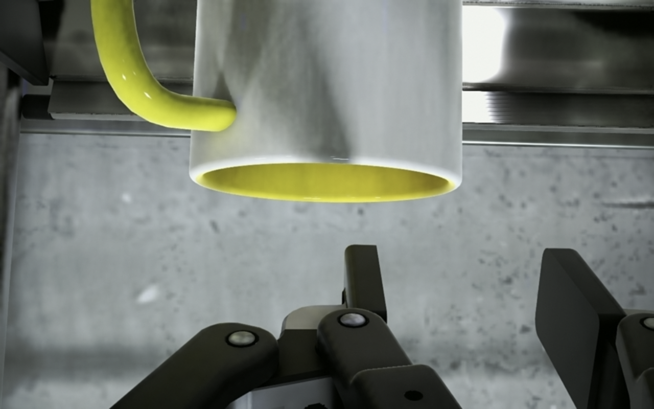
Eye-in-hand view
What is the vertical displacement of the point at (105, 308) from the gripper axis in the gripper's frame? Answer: 11.3 centimeters down
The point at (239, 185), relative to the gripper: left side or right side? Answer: left
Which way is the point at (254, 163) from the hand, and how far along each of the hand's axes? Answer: 4.9 centimeters left, 2.2 centimeters up, 2.6 centimeters forward
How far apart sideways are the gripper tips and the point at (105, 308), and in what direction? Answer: 15.8 centimeters left
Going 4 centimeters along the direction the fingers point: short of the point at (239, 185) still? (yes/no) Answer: yes
